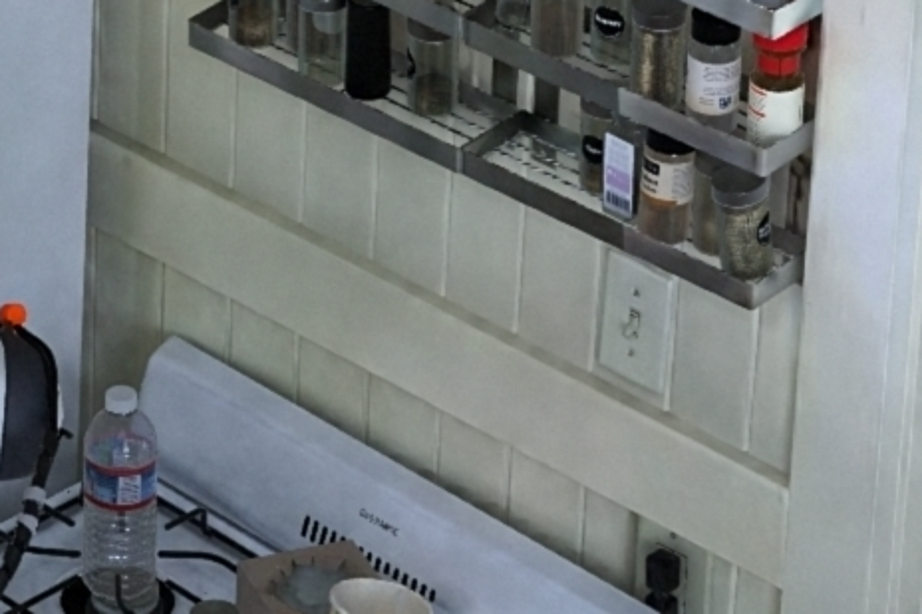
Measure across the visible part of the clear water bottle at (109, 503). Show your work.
True span ≈ 6.4 cm
Edge pixels: (83, 503), (156, 504)
Span in pixels = sqrt((156 - 83)^2 + (504 - 503)^2) = 73 px
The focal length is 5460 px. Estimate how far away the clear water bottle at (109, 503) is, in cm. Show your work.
Distance from the camera = focal length * true span / span in pixels = 5460 * 6.4 / 73 = 478.7 cm
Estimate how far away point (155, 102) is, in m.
4.902
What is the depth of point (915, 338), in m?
4.383
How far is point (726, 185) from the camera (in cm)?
434.5
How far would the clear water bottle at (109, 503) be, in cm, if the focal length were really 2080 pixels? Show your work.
Distance from the camera = focal length * true span / span in pixels = 2080 * 6.4 / 73 = 182.4 cm
